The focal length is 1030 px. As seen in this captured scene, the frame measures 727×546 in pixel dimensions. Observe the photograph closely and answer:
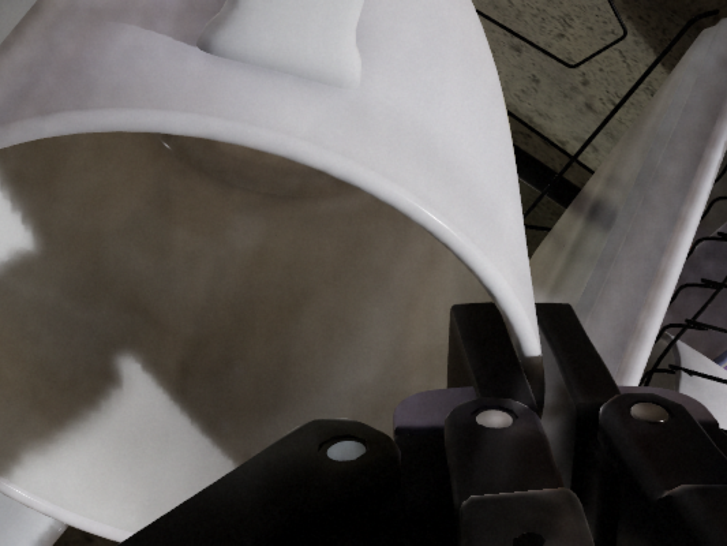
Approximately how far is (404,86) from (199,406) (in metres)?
0.099

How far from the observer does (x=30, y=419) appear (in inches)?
7.62

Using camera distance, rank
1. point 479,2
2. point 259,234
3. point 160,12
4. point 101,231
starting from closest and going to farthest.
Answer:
point 160,12
point 101,231
point 259,234
point 479,2

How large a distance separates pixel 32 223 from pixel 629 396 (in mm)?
125

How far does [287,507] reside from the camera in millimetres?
108

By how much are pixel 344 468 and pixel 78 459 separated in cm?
9.9

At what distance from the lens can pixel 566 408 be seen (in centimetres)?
14.2

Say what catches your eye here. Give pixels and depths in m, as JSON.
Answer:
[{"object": "black dish rack", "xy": [693, 321], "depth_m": 0.343}]

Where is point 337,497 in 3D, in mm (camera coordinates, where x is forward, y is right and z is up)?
(112, -3, -24)

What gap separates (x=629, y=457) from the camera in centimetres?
11.8

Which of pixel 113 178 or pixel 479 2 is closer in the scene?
pixel 113 178

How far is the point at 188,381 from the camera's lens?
0.218 meters

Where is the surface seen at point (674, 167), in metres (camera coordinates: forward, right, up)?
(0.364, 0.109, 0.037)

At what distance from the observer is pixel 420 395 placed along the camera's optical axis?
0.467 feet

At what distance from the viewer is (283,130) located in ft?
0.401

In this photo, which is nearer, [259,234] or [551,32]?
[259,234]

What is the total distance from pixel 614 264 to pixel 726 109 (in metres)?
0.086

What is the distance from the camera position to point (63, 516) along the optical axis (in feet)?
0.627
